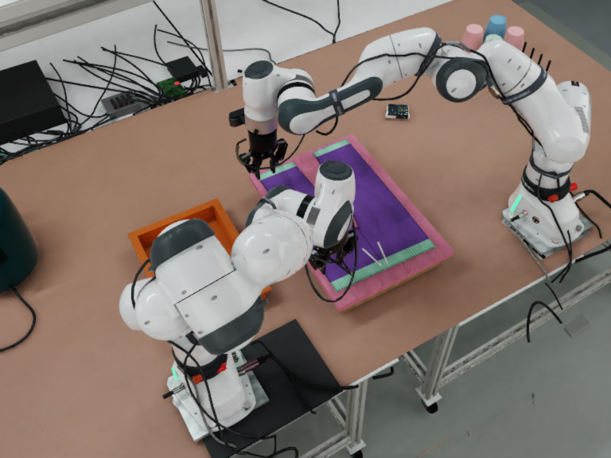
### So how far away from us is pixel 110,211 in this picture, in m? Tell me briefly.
About 1.90 m from the camera.

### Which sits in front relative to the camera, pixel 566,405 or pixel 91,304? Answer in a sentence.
It's pixel 91,304.

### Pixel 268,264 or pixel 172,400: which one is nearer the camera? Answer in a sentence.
Pixel 268,264 is closest.

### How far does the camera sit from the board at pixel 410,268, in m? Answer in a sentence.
The board at pixel 410,268 sits about 1.66 m away.

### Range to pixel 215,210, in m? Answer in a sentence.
It's 1.82 m away.

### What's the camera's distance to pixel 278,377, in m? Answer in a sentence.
It's 1.55 m away.

